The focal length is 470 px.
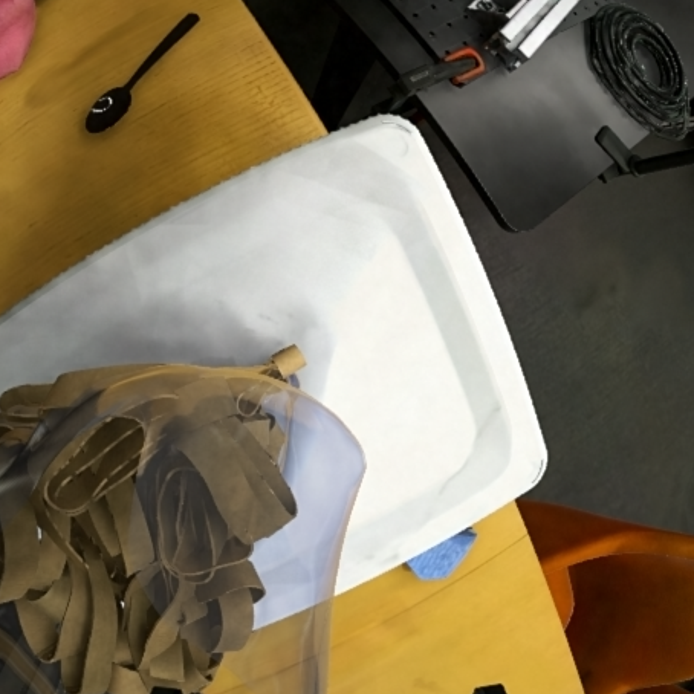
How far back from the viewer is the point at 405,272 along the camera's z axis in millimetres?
277

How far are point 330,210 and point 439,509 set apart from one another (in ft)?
0.66

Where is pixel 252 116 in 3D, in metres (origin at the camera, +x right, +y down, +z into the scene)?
(-0.083, -0.210, 0.387)

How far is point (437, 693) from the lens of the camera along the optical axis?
1.735 feet

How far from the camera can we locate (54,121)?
34.9 cm

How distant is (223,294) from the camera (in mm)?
258

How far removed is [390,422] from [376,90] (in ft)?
3.57

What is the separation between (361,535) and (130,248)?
22.8 centimetres

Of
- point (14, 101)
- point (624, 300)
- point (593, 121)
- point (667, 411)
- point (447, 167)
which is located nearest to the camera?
point (14, 101)

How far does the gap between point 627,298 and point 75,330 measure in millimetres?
1538

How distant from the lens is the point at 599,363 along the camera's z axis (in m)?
1.35

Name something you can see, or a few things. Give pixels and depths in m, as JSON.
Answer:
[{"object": "rubber band", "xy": [78, 668], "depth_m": 0.119}, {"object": "black spoon", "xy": [101, 110], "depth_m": 0.353}]

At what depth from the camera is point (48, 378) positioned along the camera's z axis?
243mm

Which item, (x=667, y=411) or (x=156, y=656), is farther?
(x=667, y=411)

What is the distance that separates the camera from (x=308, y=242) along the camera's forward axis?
26.4 centimetres

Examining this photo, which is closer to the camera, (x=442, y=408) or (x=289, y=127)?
(x=442, y=408)

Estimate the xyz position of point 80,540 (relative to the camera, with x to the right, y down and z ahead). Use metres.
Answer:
(-0.096, 0.070, 0.141)

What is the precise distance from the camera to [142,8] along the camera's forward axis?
1.141ft
